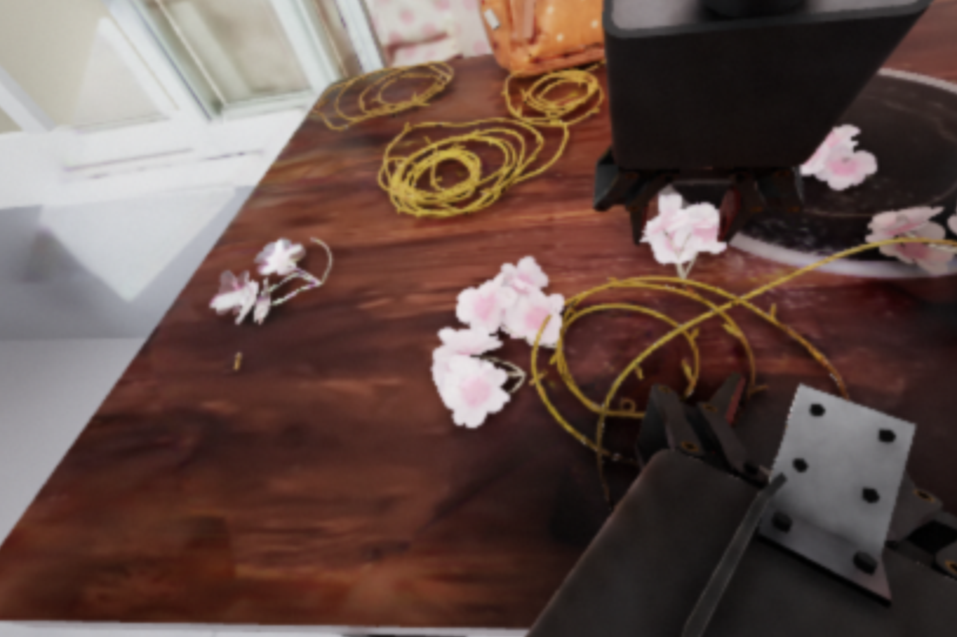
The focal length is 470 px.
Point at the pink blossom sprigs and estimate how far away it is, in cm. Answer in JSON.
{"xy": [697, 226], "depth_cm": 34.4}
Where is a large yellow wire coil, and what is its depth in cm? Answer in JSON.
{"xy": [440, 156], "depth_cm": 50.0}
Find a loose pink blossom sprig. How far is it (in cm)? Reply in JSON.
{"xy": [276, 252], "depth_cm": 40.7}
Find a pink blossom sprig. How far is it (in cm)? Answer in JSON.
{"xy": [464, 351], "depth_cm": 30.4}
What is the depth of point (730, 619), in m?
0.095
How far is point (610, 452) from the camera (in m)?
0.262
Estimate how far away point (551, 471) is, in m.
0.269
